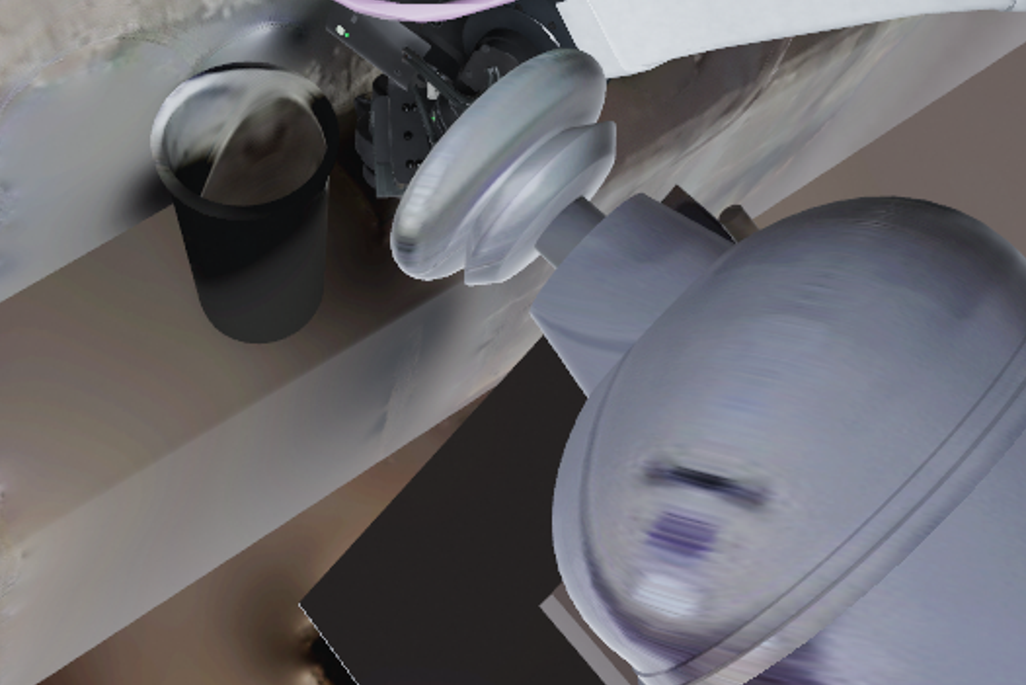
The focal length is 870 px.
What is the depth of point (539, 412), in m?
0.434
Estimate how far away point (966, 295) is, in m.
0.211
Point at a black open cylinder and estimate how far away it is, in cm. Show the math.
Position in the image: (240, 250)
Edges: (173, 202), (327, 202)
Apparent size = 327 - 173 = 154 px
Actual size ≈ 9.7 cm
Depth = focal length × actual size / apparent size = 870 × 9.7 / 154 = 54.8 cm
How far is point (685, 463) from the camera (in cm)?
21.5
